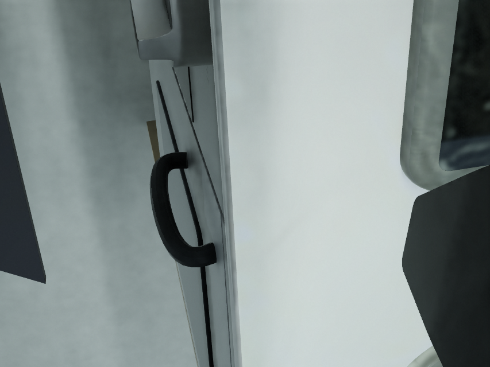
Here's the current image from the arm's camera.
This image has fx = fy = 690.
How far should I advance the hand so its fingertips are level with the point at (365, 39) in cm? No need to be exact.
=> 7 cm
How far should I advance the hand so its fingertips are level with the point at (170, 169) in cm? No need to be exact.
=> 23 cm
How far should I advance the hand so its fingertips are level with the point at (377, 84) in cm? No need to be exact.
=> 7 cm
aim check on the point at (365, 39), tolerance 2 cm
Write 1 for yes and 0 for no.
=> 0
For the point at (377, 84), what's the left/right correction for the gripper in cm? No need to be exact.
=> Right by 5 cm
